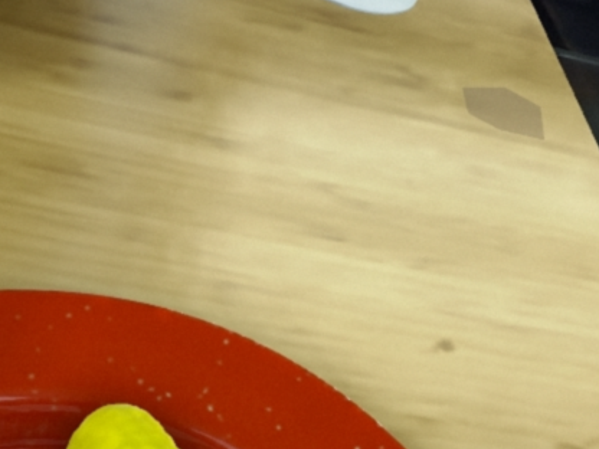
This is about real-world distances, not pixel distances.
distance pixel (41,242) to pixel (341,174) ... 14.8 cm
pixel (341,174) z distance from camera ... 39.5 cm
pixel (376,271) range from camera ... 35.1 cm
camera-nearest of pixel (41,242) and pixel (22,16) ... pixel (41,242)
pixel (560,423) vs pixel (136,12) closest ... pixel (560,423)
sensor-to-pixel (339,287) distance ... 33.8 cm
